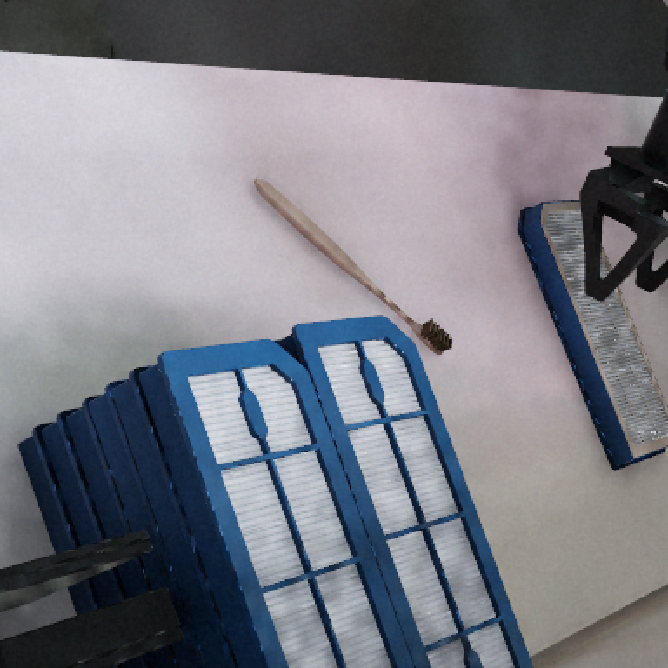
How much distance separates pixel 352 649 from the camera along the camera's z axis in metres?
0.58

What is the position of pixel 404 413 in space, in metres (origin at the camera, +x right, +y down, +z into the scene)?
(0.034, 0.038, 0.673)

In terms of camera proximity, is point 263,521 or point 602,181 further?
point 602,181

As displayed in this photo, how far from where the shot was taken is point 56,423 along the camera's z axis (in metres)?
0.61

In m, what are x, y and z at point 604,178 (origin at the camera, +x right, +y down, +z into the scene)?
(0.185, -0.106, 0.984)

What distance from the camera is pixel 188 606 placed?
1.858 ft

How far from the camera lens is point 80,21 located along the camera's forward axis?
5.304ft

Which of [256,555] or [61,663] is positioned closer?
[61,663]

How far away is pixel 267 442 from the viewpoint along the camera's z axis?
1.924 feet

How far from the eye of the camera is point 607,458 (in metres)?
1.02

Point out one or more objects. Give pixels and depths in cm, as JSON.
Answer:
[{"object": "long wooden brush", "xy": [317, 237], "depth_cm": 85.0}, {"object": "blue filter", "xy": [394, 470], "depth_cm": 64.9}]

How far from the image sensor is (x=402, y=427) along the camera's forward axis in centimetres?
66.8

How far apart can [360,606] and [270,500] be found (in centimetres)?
6.3

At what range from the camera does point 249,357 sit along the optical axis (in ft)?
1.97

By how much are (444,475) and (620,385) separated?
1.296 feet

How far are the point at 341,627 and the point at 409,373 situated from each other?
15.0 centimetres

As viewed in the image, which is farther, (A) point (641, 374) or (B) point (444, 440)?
(A) point (641, 374)

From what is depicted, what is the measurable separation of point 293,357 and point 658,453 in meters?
0.52
